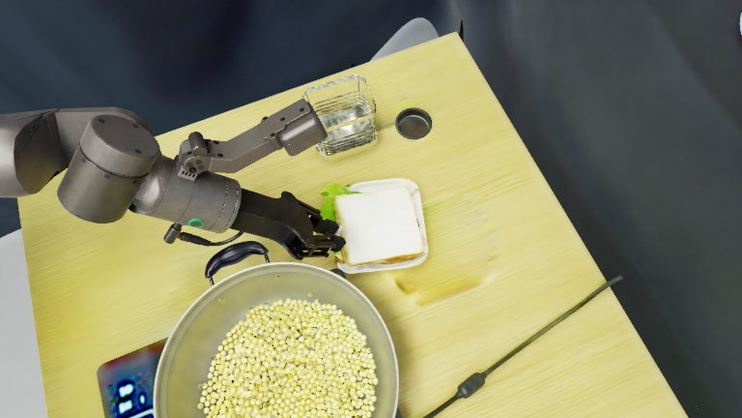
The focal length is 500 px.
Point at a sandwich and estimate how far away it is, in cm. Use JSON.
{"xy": [387, 234], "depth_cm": 72.7}
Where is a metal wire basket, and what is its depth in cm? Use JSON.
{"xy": [343, 129], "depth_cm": 83.1}
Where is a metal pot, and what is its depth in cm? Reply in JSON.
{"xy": [217, 304], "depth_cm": 62.7}
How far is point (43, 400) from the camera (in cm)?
140.7
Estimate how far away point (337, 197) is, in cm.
74.0
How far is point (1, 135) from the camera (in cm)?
38.5
